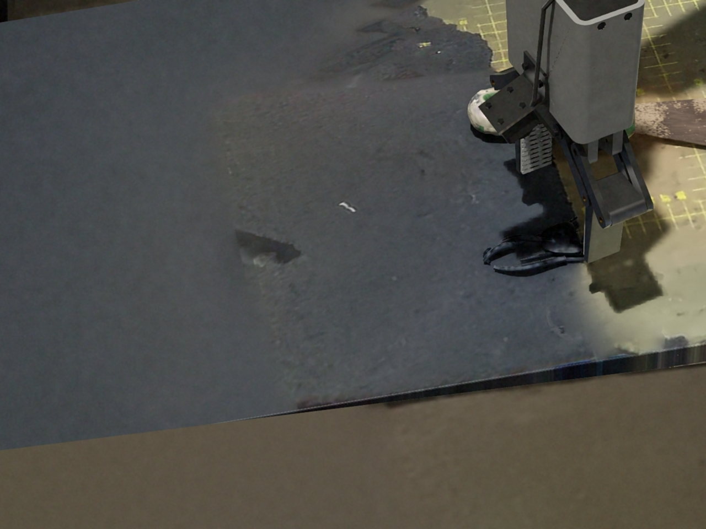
what is distance of the surface at (x=501, y=392) to the camera
No need to be exact. Reply in plain English.
Answer: 103 cm.
Depth reading at the surface at (x=593, y=215)? No need to be exact. Reply in plain English.
Answer: Close to 106 cm.
Quick one: depth of the surface at (x=336, y=479)? No need to be exact. Reply in plain English.
Answer: About 100 cm.
